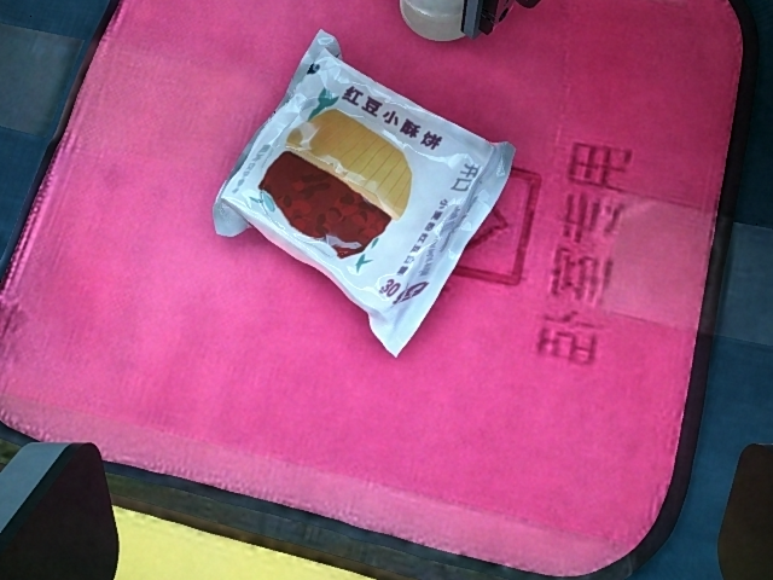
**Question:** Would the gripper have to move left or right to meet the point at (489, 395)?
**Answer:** right

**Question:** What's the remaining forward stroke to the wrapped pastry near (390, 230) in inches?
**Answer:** 6.8

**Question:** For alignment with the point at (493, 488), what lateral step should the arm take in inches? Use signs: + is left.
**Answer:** -1.5

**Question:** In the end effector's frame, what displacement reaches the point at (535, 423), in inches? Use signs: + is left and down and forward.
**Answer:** (-2.2, 3.7, 5.9)

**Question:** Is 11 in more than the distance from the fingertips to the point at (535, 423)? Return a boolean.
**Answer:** true

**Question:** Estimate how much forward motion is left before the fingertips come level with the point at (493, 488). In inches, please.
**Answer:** 5.3

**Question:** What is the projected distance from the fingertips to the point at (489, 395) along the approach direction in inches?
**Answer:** 6.1

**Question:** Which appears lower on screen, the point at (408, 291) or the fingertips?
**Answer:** the fingertips

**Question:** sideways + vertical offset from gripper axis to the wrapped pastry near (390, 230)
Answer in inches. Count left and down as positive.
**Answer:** (0.1, 0.8)

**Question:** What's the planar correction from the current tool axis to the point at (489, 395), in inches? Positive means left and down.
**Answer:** (-1.5, 3.4)

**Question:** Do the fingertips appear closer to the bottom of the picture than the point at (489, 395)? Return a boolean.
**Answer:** true

